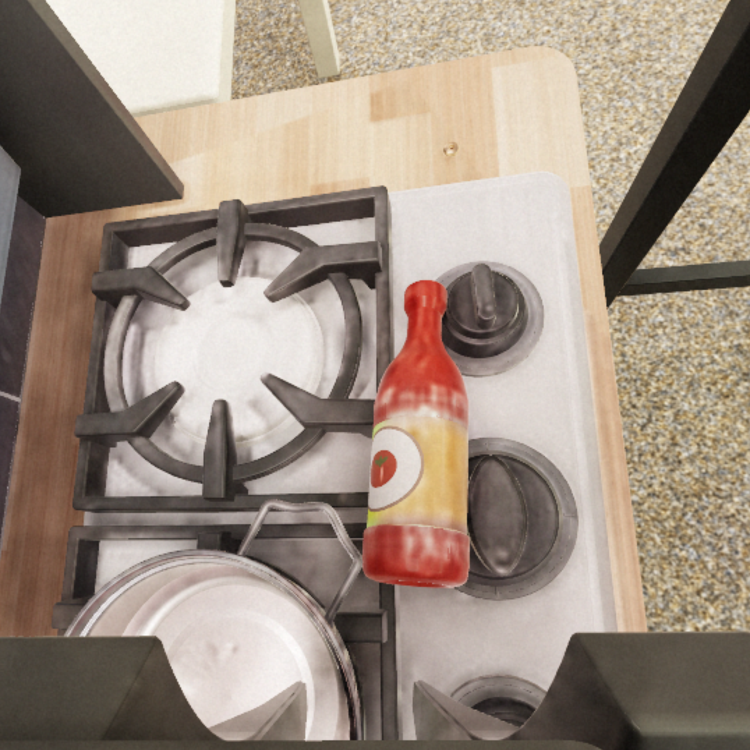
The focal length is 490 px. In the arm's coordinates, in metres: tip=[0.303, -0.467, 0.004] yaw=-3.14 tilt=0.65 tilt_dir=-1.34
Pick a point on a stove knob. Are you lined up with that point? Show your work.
Stove knob: pixel (491, 301)
Going straight down, the gripper lands at: (373, 666)
Gap right in the image: about 0.047 m
Gap up in the image: about 0.128 m
Image right, in the arm's axes = (cos(yaw), sin(yaw)) = (cos(-3.14), sin(-3.14)) = (-1.000, -0.002)
Image up, in the arm's axes = (-sin(yaw), cos(yaw)) = (0.002, -1.000)
Move = gap right * image right + gap up * image up = 0.047 * (-1.000, -0.002) + 0.128 * (0.002, -1.000) = (-0.047, -0.128) m
Target = tip + move = (0.303, -0.467) + (-0.047, -0.128) = (0.256, -0.595) m
Length of the move = sqrt((-0.047)^2 + (-0.128)^2) = 0.136 m
Lined up (within 0.02 m)? 0.136 >= 0.02, so no
